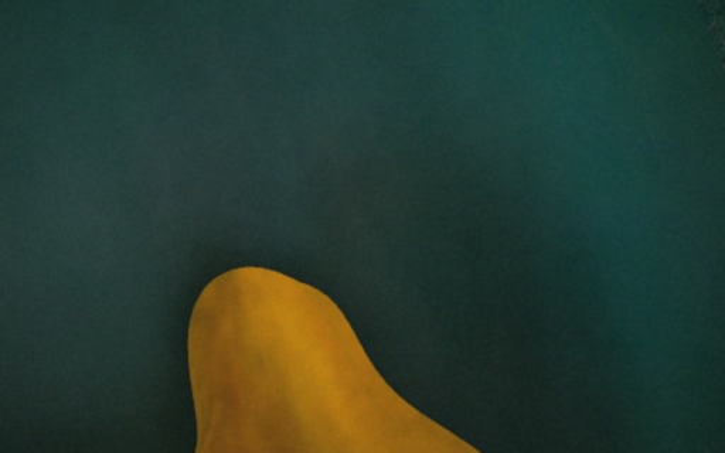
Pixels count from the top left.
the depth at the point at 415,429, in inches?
roughly 4 in
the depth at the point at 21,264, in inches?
roughly 4 in
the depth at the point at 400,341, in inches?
roughly 5 in
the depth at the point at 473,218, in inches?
roughly 6 in
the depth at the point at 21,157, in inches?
roughly 4 in
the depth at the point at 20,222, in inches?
roughly 4 in
